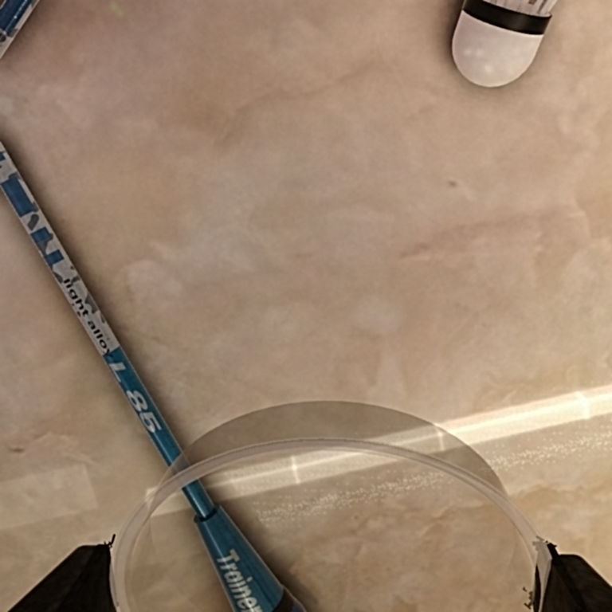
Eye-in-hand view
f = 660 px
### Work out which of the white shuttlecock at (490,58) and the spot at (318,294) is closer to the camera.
white shuttlecock at (490,58)

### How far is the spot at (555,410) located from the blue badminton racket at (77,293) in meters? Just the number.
0.183

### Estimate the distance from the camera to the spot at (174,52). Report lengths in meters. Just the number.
0.213

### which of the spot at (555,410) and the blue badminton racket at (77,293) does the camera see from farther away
spot at (555,410)

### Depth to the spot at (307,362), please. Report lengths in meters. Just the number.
0.244

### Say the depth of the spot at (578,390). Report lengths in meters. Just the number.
0.255

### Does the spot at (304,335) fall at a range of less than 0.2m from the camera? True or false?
False.

